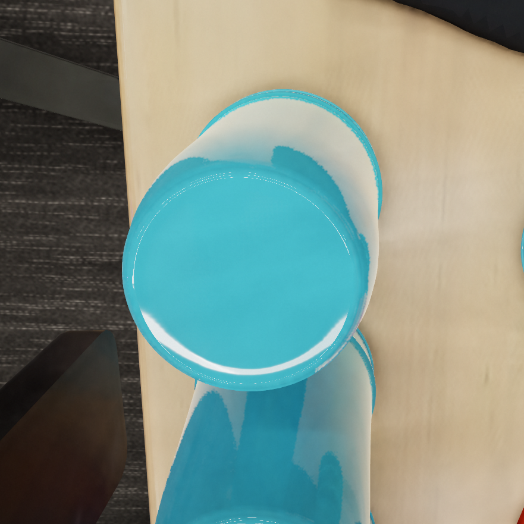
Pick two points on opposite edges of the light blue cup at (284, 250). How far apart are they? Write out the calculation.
True size ≈ 5.1 cm
Opposite edges: (151, 184), (371, 294)
Size in the image = √((371 − 151)² + (294 − 184)²) = 246 px
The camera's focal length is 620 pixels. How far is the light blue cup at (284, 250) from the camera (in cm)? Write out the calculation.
Distance = focal length × true size / size in the image = 620 × 5.1 / 246 = 12.9 cm
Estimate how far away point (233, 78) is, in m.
0.231
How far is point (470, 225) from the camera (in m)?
0.248
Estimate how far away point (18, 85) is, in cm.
111.3
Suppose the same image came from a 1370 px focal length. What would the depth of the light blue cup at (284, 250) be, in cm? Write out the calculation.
Distance = focal length × true size / size in the image = 1370 × 5.1 / 246 = 28.4 cm
